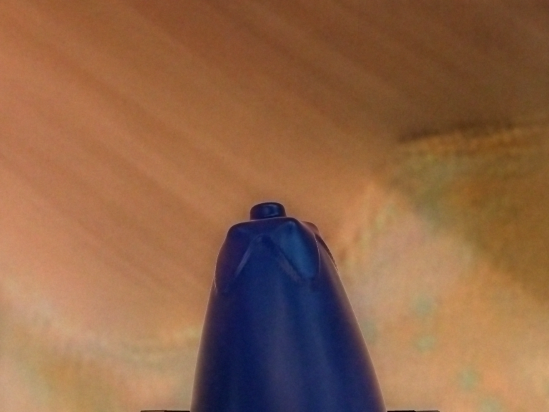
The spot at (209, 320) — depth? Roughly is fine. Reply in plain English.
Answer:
The camera is 7 centimeters from the spot at (209, 320).
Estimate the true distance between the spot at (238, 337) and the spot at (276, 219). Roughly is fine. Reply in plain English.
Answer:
Best guess: 2 centimeters.
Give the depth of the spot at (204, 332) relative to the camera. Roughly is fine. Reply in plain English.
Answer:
Close to 7 centimeters.
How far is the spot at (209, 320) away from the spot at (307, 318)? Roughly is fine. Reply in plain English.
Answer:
It's about 2 centimeters.
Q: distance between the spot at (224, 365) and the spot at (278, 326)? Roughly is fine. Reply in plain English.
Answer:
That's roughly 1 centimeter.
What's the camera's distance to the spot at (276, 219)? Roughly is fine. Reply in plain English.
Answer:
It's 7 centimeters away.
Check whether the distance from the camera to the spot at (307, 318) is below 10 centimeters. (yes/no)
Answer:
Yes.
